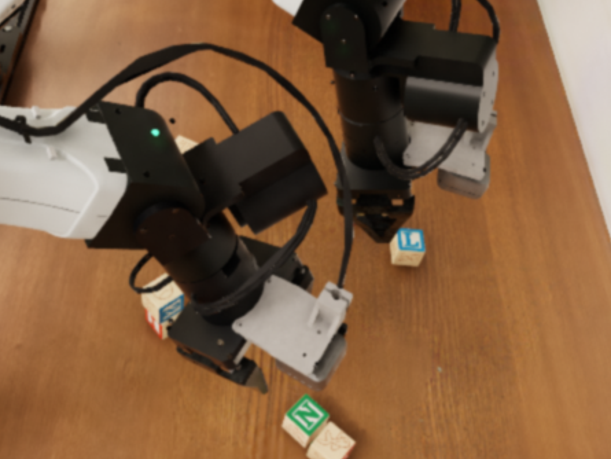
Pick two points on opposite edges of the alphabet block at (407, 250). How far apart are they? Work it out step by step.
Actual span ≈ 4.1 cm
Edges: (407, 228), (407, 265)
Span in the image = 265 - 228 = 37 px
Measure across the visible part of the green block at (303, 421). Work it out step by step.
Actual span ≈ 3.9 cm
Edges: (291, 435), (319, 405)
Span in the image = √((319 - 291)² + (435 - 405)²) = 41 px
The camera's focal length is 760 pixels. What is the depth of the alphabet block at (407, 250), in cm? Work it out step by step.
Depth = focal length × actual span / span in the image = 760 × 4.1 / 37 = 84.2 cm
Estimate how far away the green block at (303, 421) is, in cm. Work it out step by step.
Depth = focal length × actual span / span in the image = 760 × 3.9 / 41 = 72.3 cm
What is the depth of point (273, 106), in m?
0.98
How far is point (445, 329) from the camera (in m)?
0.81
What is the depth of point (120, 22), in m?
1.05
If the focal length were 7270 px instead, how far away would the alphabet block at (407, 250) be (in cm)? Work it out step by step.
Depth = focal length × actual span / span in the image = 7270 × 4.1 / 37 = 805.6 cm
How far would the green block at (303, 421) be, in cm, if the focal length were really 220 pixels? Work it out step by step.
Depth = focal length × actual span / span in the image = 220 × 3.9 / 41 = 20.9 cm
